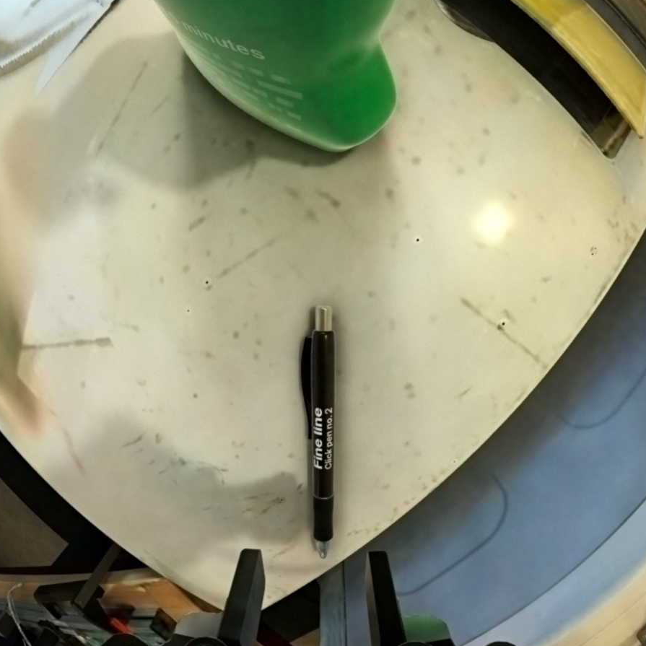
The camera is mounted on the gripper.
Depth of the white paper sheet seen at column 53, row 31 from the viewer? 12.8 cm
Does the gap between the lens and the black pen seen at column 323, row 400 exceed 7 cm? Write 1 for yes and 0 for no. 1
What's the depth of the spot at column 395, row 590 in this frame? 23.8 cm
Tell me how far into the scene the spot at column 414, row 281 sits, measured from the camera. 15.6 cm
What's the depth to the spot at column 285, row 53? 7.4 cm
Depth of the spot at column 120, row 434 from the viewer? 17.8 cm
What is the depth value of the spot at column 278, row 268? 15.8 cm
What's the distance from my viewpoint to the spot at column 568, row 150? 13.9 cm
